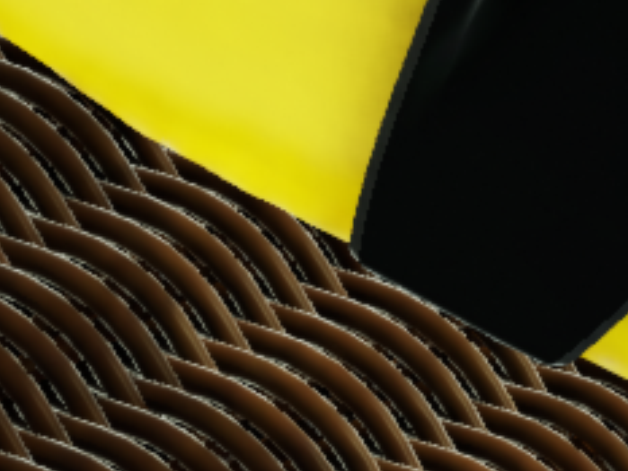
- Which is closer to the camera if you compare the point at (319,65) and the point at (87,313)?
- The point at (319,65).
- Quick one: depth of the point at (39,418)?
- About 42.9 cm.
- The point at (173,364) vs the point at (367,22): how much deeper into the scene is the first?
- About 7.3 cm.
